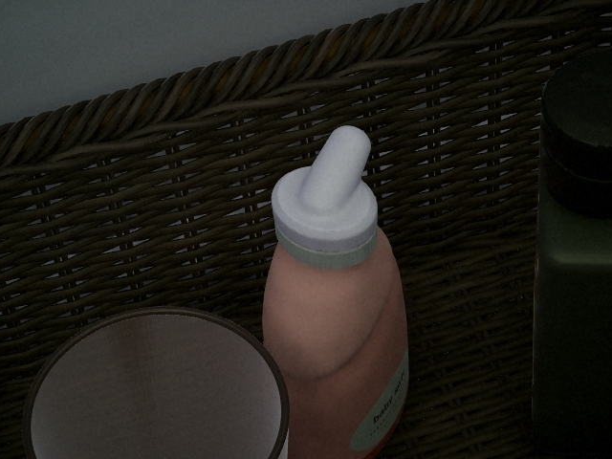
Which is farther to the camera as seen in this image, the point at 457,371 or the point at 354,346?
the point at 457,371

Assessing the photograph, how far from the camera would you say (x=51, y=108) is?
0.70m

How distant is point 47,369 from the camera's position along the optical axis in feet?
1.96

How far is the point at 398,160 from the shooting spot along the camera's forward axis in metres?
0.70

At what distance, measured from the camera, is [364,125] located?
683mm

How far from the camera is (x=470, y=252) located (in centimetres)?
73.3

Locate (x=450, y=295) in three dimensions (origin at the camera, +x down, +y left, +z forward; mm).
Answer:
(21, -47, 731)

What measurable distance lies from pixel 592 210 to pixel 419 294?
4.86 inches

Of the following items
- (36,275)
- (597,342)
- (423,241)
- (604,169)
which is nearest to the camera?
(604,169)

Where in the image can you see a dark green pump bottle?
(576, 285)

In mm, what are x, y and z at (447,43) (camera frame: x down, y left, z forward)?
(-55, -42, 671)

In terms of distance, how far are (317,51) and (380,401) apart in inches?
4.10

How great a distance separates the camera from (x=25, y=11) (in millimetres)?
670

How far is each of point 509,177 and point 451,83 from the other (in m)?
0.05

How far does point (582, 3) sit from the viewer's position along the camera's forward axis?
0.68 meters

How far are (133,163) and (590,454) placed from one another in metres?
0.16

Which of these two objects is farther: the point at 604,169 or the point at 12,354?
the point at 12,354

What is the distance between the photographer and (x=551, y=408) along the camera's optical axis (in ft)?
2.17
